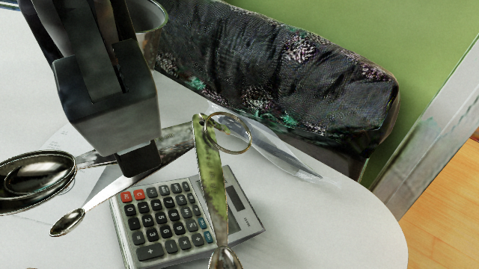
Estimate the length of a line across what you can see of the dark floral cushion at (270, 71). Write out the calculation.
Real span ≈ 26.6 cm
Opposite edges: (254, 116), (288, 24)
Span in the image = √((288 − 254)² + (116 − 24)²) = 98 px
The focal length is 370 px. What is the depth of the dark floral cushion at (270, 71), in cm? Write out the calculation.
Depth = focal length × real span ÷ span in the image = 370 × 26.6 ÷ 98 = 100.4 cm
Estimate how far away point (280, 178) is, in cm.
51.3
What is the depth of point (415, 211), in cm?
167.6
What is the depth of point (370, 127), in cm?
82.8
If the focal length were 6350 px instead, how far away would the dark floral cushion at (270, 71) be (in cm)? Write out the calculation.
Depth = focal length × real span ÷ span in the image = 6350 × 26.6 ÷ 98 = 1723.6 cm
